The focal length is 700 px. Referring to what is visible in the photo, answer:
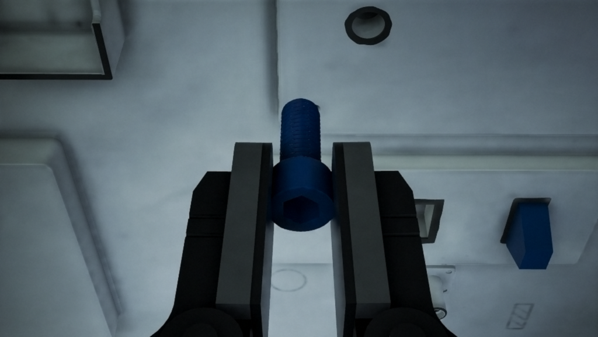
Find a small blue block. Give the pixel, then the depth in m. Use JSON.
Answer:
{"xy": [531, 226], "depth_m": 0.231}

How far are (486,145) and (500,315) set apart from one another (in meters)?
0.104

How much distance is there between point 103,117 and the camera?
0.725ft

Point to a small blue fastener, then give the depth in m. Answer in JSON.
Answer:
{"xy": [306, 205], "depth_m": 0.136}

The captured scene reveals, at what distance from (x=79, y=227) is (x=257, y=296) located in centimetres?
15.9

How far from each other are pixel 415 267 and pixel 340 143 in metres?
0.028

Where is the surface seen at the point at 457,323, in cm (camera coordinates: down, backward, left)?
(6.7, -30.5, -6.9)

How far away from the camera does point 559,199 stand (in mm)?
235

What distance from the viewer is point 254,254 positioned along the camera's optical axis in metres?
0.109

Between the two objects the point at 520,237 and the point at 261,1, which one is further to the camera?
the point at 520,237

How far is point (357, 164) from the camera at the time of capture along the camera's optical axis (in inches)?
4.84

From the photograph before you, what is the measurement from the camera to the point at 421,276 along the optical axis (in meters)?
0.111

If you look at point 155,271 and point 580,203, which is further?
point 155,271

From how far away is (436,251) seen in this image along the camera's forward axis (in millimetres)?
255

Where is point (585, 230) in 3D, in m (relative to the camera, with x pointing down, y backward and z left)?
(0.022, -0.246, -0.101)

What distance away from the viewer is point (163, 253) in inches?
10.65

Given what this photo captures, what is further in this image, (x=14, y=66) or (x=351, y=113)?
(x=351, y=113)

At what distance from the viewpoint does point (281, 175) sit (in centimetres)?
12.9

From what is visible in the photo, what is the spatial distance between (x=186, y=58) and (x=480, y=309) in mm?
170
